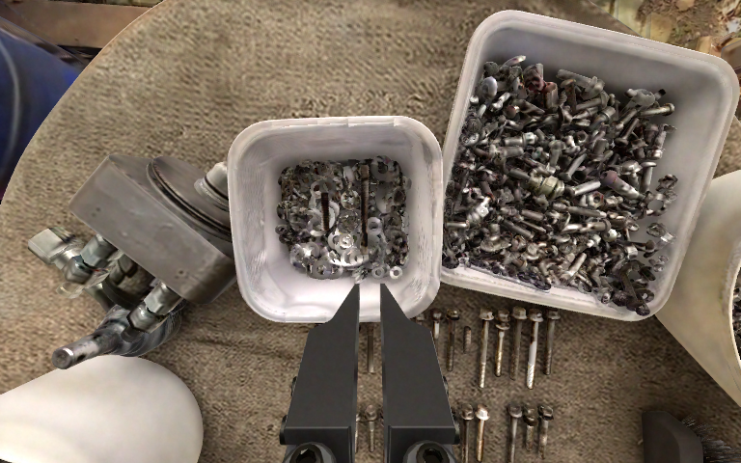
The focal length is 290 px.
Q1. remaining gripper advance to the grey wire brush near (658, 429)?
A1. It's 1.6 inches.

Q2. What's the sideways correction so the jaws line up with the small bolt near (576, 191)?
A2. 4.8 inches to the right, approximately.

Q3. Measure the gap from the fingertips to the steel valve block near (168, 265).
A3. The steel valve block near (168, 265) is 4.0 inches away.

Q4. Is the point at (484, 136) within 2 inches of the gripper's line of approach? Reply YES or NO.
A4. NO

